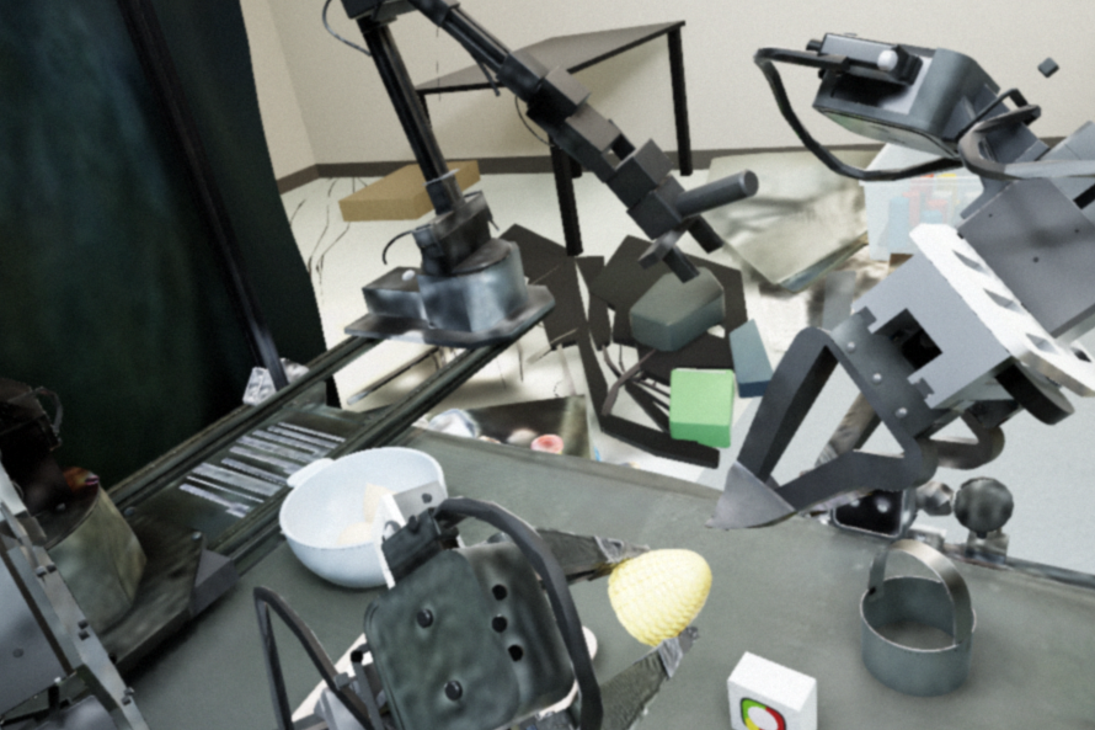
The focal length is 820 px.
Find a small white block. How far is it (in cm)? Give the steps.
Pixel: (772, 718)
Edge pixels: (727, 682), (816, 724)
Span in pixels = √((816 - 727)² + (724 - 682)²) = 98 px
Actual span ≈ 5.0 cm
Distance = focal length × actual span / span in pixels = 820 × 5.0 / 98 = 41.8 cm
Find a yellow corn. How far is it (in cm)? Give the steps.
Pixel: (674, 575)
Edge pixels: (617, 615), (709, 569)
Span in pixels = √((709 - 617)² + (615 - 569)²) = 103 px
Actual span ≈ 4.3 cm
Distance = focal length × actual span / span in pixels = 820 × 4.3 / 103 = 34.2 cm
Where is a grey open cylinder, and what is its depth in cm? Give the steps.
Pixel: (881, 593)
Edge pixels: (917, 541), (917, 696)
Span in pixels = 696 - 541 = 155 px
Actual span ≈ 8.3 cm
Distance = focal length × actual span / span in pixels = 820 × 8.3 / 155 = 43.9 cm
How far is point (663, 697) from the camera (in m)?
0.458
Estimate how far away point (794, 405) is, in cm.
25.7
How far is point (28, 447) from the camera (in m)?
0.518
